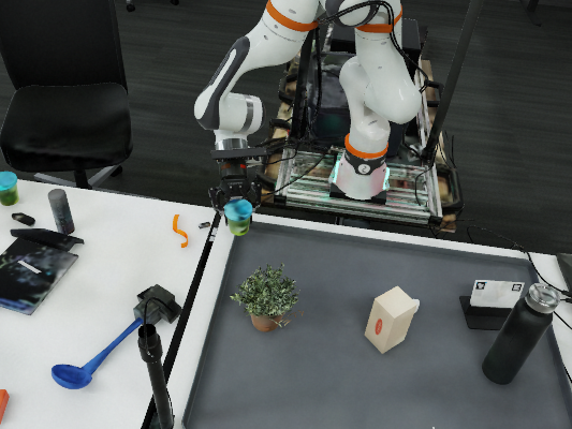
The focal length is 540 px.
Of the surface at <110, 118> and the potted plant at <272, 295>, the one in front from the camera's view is the potted plant at <272, 295>.
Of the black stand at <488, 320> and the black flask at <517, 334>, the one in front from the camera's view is the black flask.
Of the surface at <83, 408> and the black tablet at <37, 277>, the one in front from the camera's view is the surface at <83, 408>.
